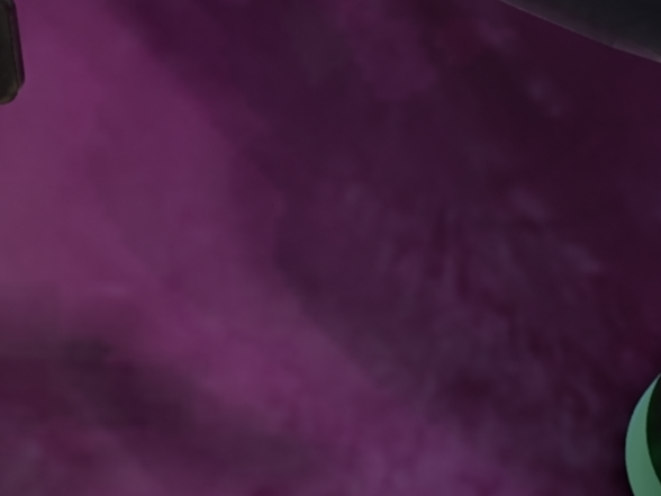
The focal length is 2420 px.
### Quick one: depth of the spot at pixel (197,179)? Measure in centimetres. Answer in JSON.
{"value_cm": 73.4}

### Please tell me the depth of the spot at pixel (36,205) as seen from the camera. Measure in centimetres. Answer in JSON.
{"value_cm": 72.6}

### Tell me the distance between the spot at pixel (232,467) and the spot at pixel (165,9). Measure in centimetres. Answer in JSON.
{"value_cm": 14.7}

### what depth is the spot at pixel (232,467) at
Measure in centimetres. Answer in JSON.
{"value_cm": 70.6}

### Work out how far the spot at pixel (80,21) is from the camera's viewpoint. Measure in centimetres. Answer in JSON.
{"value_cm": 74.7}

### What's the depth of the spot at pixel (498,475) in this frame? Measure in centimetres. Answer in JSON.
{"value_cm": 71.3}

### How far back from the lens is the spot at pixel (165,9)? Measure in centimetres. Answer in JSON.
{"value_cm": 75.1}

